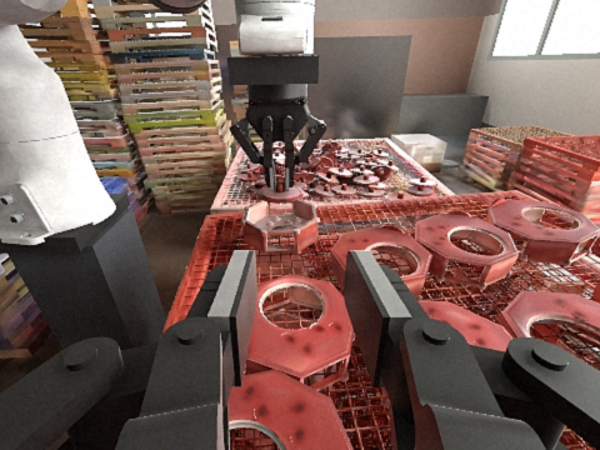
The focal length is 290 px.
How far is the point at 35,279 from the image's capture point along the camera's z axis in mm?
473

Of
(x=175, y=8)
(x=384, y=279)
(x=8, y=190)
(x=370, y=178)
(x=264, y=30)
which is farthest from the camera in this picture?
(x=370, y=178)

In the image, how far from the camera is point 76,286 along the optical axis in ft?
1.59

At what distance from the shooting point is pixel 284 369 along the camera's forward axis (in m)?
0.23

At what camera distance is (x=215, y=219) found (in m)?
0.53

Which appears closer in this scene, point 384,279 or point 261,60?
point 384,279

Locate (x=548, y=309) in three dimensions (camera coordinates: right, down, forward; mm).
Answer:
(232, 79, 286)

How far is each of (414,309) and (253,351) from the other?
0.20m

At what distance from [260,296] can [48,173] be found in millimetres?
377

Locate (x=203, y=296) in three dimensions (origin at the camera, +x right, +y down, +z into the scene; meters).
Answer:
(-0.027, 0.020, 0.079)

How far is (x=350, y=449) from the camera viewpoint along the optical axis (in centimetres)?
18.4

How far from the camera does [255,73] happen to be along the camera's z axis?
292 mm

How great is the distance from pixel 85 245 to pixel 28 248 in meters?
0.08

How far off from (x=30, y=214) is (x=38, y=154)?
0.304 feet

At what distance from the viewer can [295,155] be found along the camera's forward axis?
1.344ft

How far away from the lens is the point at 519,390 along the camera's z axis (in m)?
0.06

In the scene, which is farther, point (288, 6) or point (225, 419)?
point (288, 6)
